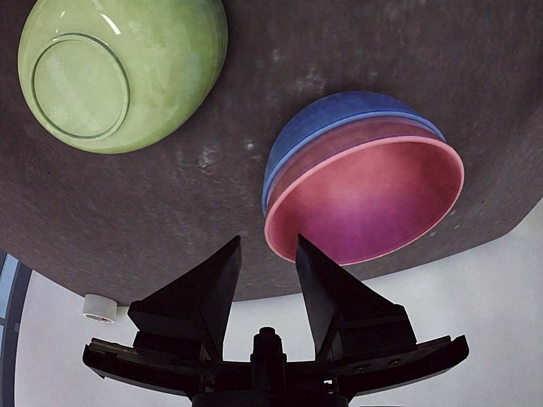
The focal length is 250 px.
If you measured from the camera, how much farther would the orange-pink bowl at (342, 207) be than the blue bowl at (340, 108) in inches? A rough figure will do. Number only.
=> 4
From the camera's point of view, is the green bowl at (139, 79) more than 7 in away?
=> No
So how far away from us is the point at (373, 186) in this picture in inches? A rough figure will do. Number only.
=> 9
What is the depth value of the point at (251, 279) in inches? A rough figure will do. Number only.
=> 19
What's the camera's distance to the point at (449, 81) in inches? A rough figure will do. Number only.
=> 7
The point at (111, 146) — depth in inches? A rough figure will do. Number only.
=> 5
